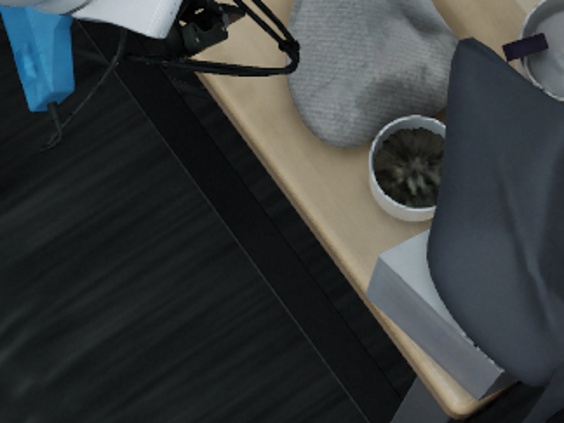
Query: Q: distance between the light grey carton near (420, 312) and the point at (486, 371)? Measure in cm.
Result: 7 cm
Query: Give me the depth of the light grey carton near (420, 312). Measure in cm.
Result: 157 cm
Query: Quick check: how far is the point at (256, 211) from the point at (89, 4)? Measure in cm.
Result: 100 cm
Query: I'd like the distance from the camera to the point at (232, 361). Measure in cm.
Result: 269 cm
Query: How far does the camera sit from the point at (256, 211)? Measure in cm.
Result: 237 cm
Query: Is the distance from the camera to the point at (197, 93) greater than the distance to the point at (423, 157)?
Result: Yes
